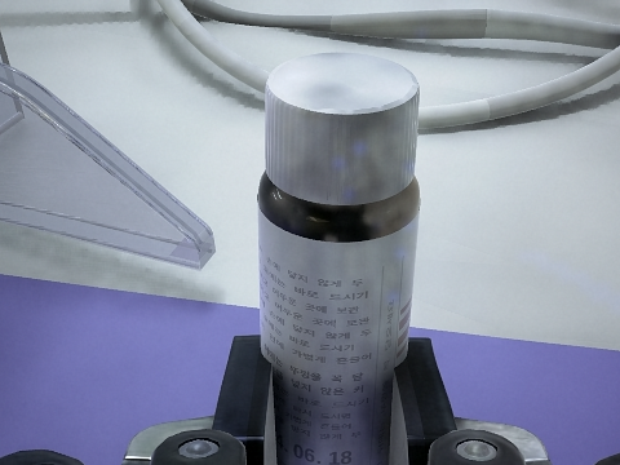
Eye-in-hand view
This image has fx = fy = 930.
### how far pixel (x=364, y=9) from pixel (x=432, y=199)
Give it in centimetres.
Taking depth into account, pixel (x=364, y=9) and pixel (x=432, y=199) are 13.4 centimetres apart.

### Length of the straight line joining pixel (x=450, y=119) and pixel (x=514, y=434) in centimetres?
Going straight from pixel (x=450, y=119) to pixel (x=514, y=434) covers 19.6 centimetres.

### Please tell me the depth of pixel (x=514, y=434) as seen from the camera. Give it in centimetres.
The z-distance from the camera to pixel (x=514, y=434) is 13.0 centimetres.

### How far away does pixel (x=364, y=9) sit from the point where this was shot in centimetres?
The camera sees pixel (x=364, y=9) at a depth of 39.0 centimetres.

